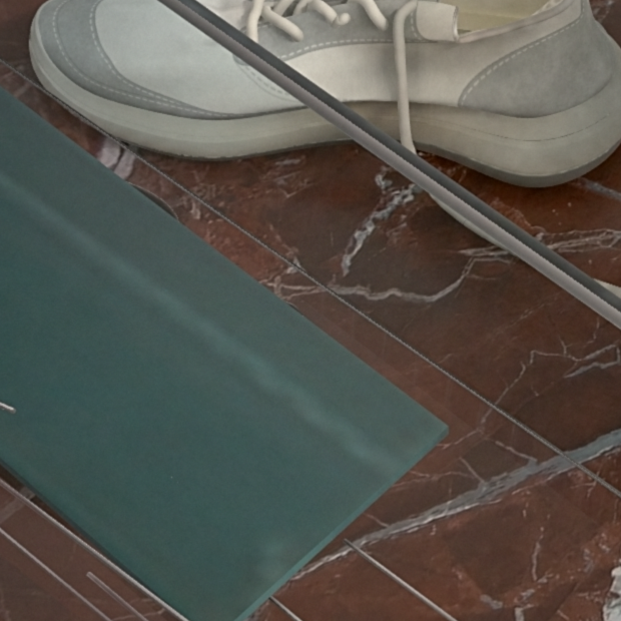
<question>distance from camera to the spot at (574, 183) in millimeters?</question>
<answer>1081</answer>
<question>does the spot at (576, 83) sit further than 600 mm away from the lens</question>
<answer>yes</answer>
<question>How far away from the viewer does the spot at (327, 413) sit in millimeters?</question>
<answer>597</answer>
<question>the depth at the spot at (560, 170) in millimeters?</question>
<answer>1069</answer>
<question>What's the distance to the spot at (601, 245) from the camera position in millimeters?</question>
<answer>1061</answer>
